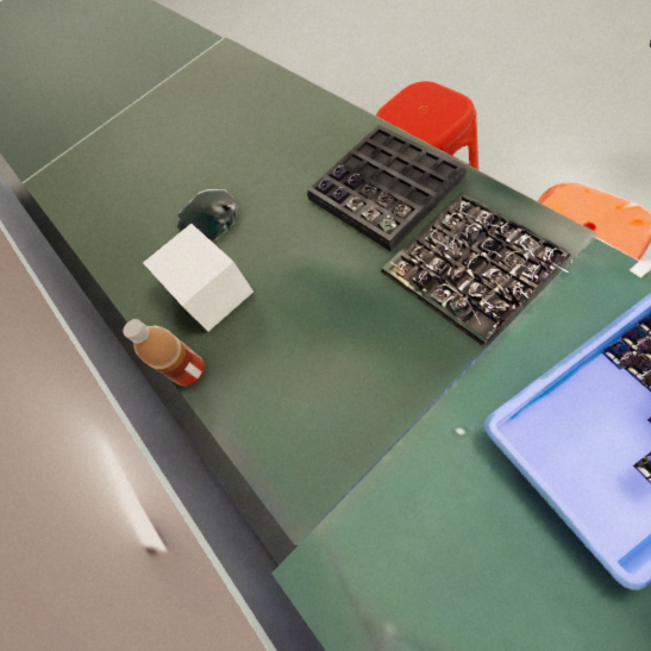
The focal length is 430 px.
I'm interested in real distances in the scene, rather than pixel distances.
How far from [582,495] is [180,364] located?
0.658 meters

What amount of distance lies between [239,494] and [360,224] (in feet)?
3.384

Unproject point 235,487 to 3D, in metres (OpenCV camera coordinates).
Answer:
(-0.310, 0.552, 1.468)

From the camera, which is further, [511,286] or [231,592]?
[231,592]

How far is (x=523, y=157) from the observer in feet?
6.067

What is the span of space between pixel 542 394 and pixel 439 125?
1.016 metres

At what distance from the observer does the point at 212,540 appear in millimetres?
1053

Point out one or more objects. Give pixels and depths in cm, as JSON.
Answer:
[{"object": "drink bottle", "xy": [169, 362], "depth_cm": 72.5}, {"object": "blue tray", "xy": [586, 401], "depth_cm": 67.3}, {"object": "white carton", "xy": [195, 276], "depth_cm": 79.4}]

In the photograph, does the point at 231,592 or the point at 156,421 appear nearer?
the point at 231,592

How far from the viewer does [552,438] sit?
659 millimetres

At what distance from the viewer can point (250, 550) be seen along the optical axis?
1.228 meters

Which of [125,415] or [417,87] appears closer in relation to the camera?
[125,415]

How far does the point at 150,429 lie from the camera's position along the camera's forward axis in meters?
1.302

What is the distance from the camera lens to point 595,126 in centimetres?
184.7

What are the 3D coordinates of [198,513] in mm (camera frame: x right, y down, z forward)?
(-330, 485, 1109)

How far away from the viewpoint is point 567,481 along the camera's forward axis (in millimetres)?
631

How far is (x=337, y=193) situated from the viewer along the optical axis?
3.012 feet

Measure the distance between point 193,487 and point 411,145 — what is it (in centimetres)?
106.9
